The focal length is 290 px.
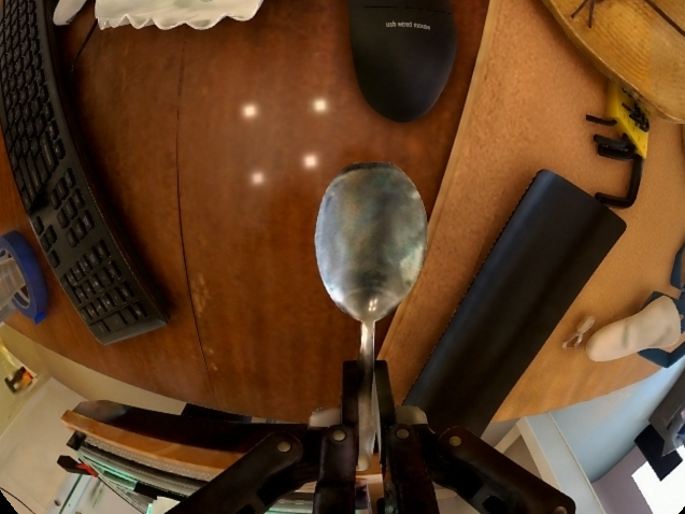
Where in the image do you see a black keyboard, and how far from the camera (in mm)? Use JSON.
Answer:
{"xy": [61, 194], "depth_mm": 157}

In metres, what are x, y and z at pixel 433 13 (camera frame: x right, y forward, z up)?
(0.048, 0.111, 0.127)

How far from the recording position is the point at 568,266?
6.99 inches

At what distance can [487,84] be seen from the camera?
0.145m

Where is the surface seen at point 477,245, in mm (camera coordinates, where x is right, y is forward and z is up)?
(93, 188, 7)

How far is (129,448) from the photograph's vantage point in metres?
0.296

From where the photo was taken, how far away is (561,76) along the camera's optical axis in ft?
0.449

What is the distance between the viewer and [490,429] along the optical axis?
4.852 ft

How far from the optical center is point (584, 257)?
0.168m

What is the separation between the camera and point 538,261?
0.180 meters

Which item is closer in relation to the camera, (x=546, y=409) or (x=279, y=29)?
(x=279, y=29)

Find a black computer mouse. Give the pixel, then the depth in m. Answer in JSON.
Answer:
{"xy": [404, 30], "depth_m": 0.114}

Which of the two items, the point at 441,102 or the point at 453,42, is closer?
the point at 453,42

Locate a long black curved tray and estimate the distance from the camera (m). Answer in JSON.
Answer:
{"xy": [488, 353], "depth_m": 0.219}

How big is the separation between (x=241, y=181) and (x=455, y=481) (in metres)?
0.198

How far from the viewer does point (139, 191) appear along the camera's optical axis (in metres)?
0.181

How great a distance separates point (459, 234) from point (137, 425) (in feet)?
1.725

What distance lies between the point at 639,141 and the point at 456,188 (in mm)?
173

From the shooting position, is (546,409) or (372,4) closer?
(372,4)

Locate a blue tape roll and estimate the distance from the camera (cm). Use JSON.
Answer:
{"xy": [23, 252], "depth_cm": 18.8}

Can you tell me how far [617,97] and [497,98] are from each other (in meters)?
0.110

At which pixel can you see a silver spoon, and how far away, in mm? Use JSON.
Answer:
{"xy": [351, 243], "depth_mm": 110}
